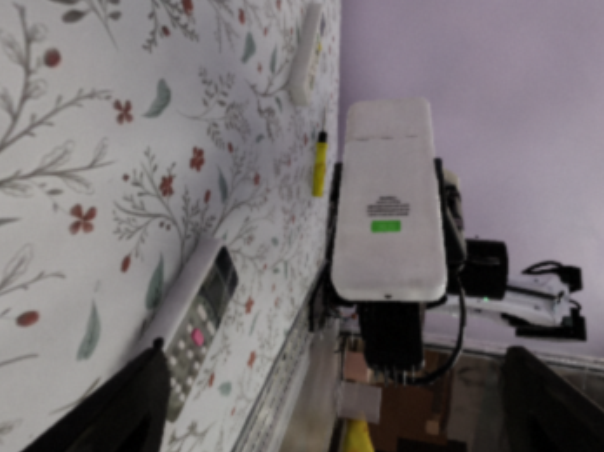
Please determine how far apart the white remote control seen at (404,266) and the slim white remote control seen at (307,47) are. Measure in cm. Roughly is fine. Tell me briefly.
Just about 35 cm.

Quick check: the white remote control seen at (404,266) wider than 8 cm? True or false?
false

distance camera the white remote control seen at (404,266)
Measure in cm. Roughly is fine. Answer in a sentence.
I'd estimate 17 cm.

